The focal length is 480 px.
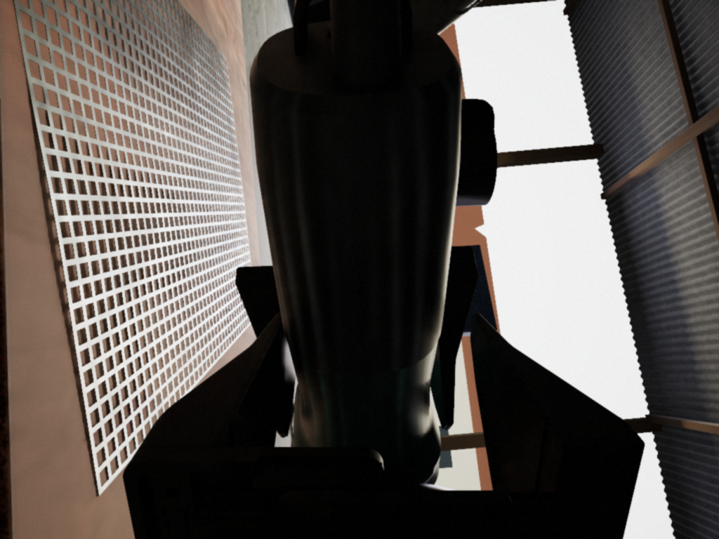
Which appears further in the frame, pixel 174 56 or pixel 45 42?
pixel 174 56

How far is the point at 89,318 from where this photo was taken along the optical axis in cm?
31.4

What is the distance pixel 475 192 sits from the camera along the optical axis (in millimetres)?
311

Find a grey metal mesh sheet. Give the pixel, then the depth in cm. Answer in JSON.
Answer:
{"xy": [121, 307], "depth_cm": 35.8}

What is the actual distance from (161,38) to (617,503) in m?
0.546

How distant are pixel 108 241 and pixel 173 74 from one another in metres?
0.249

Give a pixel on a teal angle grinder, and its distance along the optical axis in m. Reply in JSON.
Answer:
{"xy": [335, 124], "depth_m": 0.099}

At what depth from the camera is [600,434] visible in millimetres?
120

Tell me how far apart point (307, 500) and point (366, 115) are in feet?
0.265

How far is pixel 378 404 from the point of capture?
170 millimetres

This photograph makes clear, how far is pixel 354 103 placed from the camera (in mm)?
98

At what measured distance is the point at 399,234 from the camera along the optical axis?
11.9cm

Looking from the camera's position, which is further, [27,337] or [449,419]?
[27,337]

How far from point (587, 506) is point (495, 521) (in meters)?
0.038

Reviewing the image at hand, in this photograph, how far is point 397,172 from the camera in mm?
108

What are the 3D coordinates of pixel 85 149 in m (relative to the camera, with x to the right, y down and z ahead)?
(-0.189, -0.083, 0.331)

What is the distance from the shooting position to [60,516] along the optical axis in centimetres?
27.0

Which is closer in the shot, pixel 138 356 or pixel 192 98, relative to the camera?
pixel 138 356

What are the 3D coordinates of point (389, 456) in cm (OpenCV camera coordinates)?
(1.2, 7.7, 19.8)
